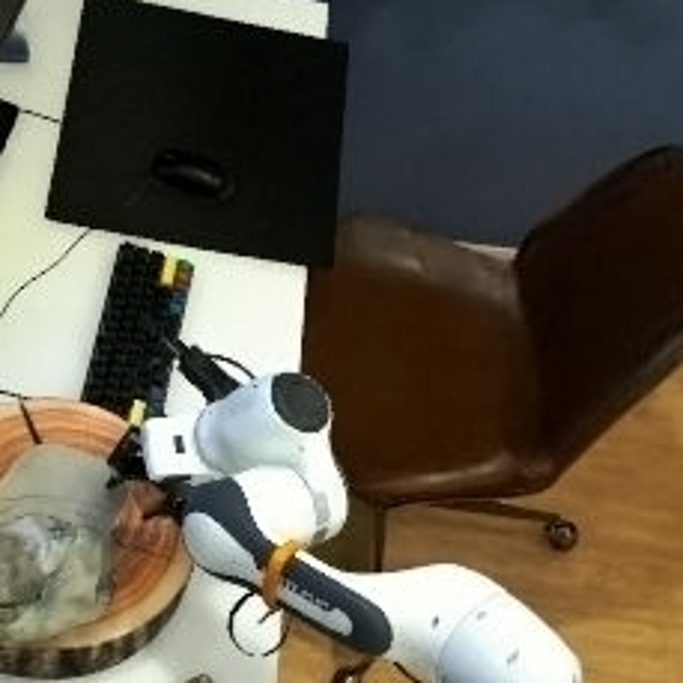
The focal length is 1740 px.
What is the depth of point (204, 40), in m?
2.60
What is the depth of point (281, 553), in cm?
165.3
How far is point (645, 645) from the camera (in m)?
3.08
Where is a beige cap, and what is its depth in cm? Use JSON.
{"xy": [52, 592], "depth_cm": 191.3}
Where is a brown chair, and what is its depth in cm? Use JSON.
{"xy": [606, 311], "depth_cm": 264.0}
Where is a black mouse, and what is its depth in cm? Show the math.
Position in the image: (198, 180)
Edges: (149, 162), (232, 186)
Apparent size = sqrt((232 - 149)**2 + (186 - 162)**2) = 86 px
True size ~ 12.0 cm
Depth = focal length * true size / apparent size = 1740 * 12.0 / 86 = 242.8 cm
